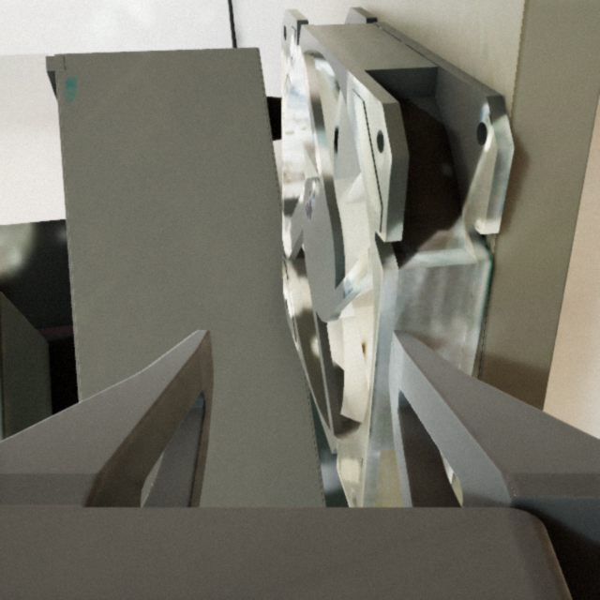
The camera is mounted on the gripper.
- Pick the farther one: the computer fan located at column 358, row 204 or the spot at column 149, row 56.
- The spot at column 149, row 56 lies farther out.
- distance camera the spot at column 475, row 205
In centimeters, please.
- The camera is 14.6 cm from the spot at column 475, row 205.
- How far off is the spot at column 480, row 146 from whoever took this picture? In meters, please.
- Depth: 0.141 m.
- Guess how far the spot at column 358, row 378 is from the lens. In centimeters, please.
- 21.0 cm, roughly.
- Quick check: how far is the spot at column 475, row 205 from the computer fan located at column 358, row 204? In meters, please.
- The distance is about 0.051 m.
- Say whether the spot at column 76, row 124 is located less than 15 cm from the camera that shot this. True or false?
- False
